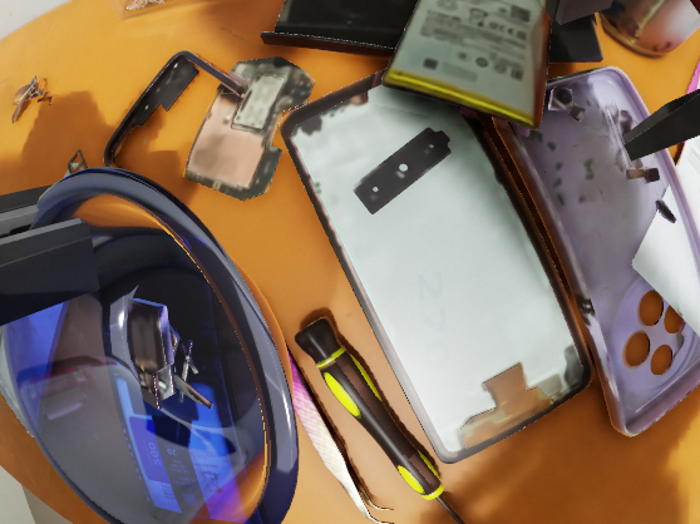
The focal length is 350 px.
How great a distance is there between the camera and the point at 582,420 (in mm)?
134

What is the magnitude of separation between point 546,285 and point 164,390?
0.16m

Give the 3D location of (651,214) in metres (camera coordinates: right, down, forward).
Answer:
(0.152, -0.019, 0.129)

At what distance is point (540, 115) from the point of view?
119 millimetres

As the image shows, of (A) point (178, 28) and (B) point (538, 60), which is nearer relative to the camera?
(B) point (538, 60)

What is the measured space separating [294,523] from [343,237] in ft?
0.49

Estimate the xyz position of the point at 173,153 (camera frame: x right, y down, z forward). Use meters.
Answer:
(-0.092, -0.054, 0.160)

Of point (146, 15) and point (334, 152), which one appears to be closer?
point (334, 152)

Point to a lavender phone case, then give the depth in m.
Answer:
(609, 209), 0.133 m

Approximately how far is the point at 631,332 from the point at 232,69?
241mm

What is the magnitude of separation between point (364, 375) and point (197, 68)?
6.99 inches

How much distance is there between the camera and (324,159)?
0.467 feet

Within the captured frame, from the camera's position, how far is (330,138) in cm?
14.2

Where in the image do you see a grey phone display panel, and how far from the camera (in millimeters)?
(456, 314), 136 millimeters

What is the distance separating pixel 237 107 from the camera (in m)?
0.15

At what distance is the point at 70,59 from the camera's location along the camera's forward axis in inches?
6.92

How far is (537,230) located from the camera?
134mm

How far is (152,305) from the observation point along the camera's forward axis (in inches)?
4.48
